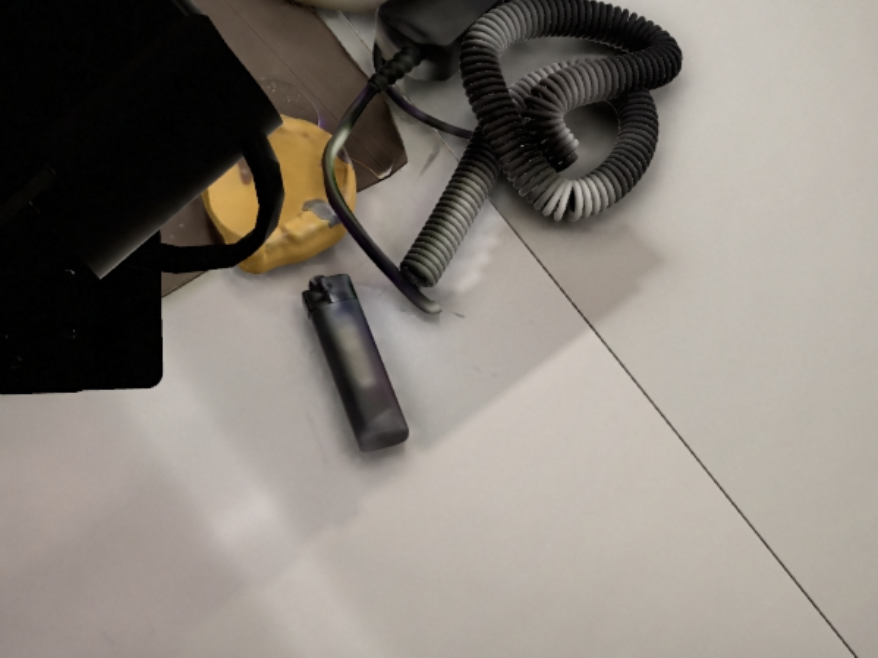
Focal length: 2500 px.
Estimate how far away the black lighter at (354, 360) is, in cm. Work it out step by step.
True span ~ 1.9 cm
Endpoints: (329, 370), (378, 351)
Span in the image = sqrt((378 - 329)**2 + (370 - 351)**2) = 53 px
Distance from the camera = focal length * true span / span in the image = 2500 * 1.9 / 53 = 89.6 cm
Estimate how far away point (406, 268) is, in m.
0.950
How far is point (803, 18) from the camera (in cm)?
104.6
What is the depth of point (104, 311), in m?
0.694
